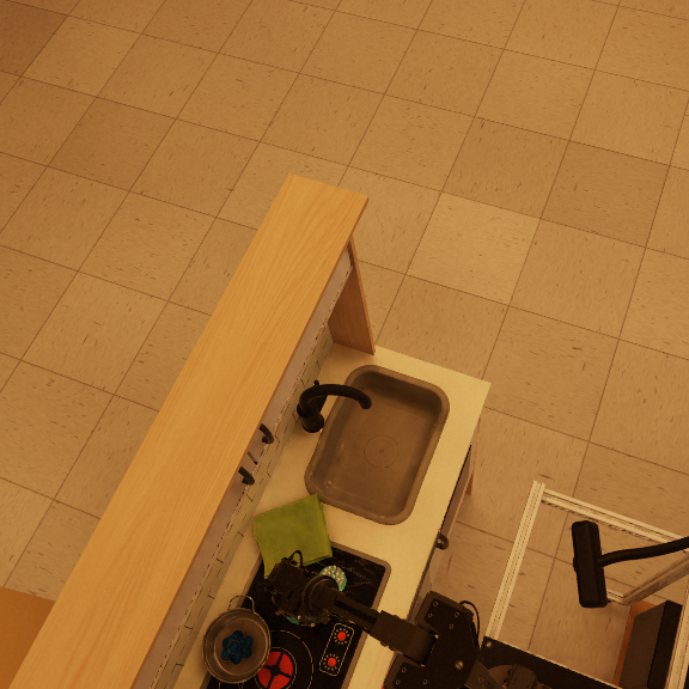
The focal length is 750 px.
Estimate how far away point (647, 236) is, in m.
2.142
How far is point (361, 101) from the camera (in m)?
2.430
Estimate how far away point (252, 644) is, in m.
1.085
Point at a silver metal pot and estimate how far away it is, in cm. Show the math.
Position in the image: (256, 626)
Edge pixels: (211, 622), (262, 667)
Size in pixels = √((262 - 211)² + (667 - 622)²) = 68 px
Physical size ≈ 9.7 cm
Depth = focal length × physical size / size in pixels = 750 × 9.7 / 68 = 107.0 cm
